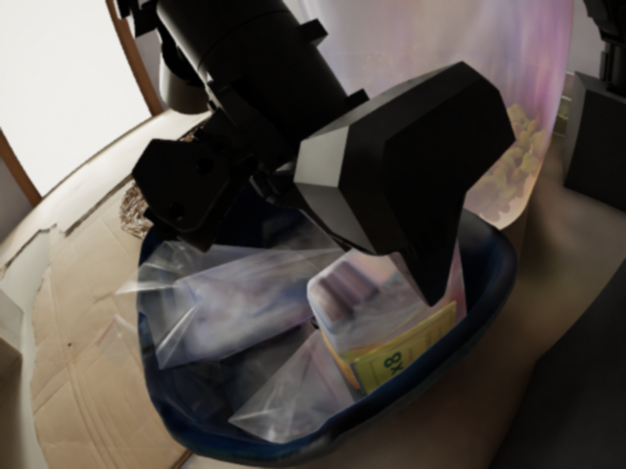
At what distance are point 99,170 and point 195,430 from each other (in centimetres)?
117.7

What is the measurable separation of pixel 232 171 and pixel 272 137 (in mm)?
21

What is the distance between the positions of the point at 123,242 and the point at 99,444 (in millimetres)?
354

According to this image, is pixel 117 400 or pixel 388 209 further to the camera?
pixel 117 400

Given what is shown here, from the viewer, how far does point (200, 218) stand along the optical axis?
0.294ft

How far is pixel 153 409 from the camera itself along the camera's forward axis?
202 millimetres

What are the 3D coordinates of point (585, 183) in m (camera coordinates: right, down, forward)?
(0.383, -0.072, 0.257)

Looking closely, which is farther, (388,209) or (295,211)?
(295,211)

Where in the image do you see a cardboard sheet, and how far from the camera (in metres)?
(87, 196), 0.683 metres

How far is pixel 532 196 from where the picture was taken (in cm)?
29.4

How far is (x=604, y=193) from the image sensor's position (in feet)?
0.779

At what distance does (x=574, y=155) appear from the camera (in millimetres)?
251

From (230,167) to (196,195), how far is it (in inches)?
0.95

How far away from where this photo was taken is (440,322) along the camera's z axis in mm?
161

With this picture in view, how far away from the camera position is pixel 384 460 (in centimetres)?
14.9

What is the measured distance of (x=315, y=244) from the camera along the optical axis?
266mm

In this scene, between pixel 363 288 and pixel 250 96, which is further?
pixel 363 288

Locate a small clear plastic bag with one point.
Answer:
[113,341]

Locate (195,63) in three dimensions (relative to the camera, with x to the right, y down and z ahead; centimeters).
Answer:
(-5.5, -8.0, 10.6)
